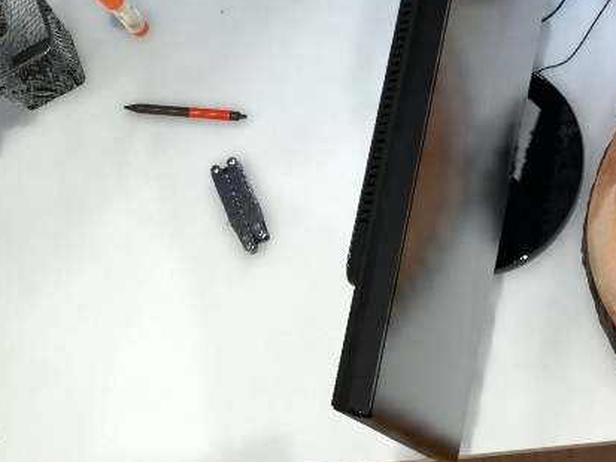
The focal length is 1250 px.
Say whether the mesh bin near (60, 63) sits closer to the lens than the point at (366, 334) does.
No
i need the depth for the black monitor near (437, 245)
About 821 mm
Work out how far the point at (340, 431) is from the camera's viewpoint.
About 1152 mm
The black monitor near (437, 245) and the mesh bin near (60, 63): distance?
About 618 mm
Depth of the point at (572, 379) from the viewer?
About 1113 mm
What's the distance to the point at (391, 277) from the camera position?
About 726 mm
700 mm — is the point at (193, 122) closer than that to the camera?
No
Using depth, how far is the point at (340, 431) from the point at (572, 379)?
About 212 mm
